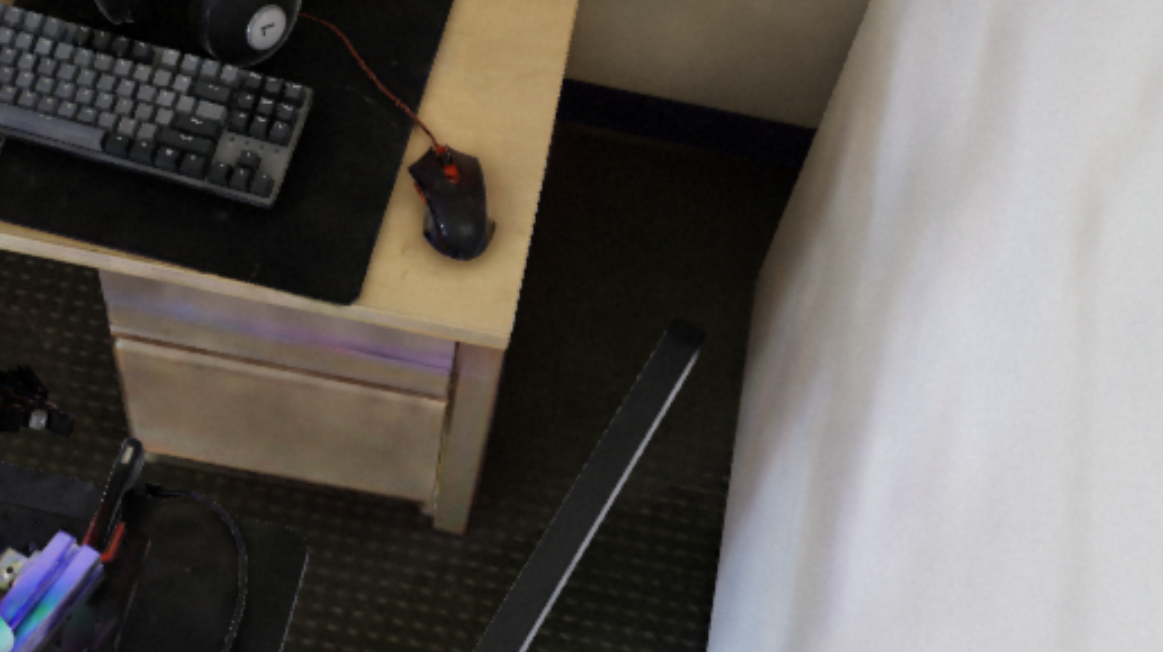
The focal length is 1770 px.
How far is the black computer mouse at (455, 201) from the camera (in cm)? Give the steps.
Actual size ≈ 6.0 cm
Endpoints: (423, 210), (485, 194)
Size in the image = √((485 − 423)² + (210 − 194)²) = 64 px
Distance = focal length × actual size / size in the image = 1770 × 6.0 / 64 = 165.9 cm
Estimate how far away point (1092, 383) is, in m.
0.995
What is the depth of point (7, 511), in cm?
150.5
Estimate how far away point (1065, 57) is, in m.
1.184
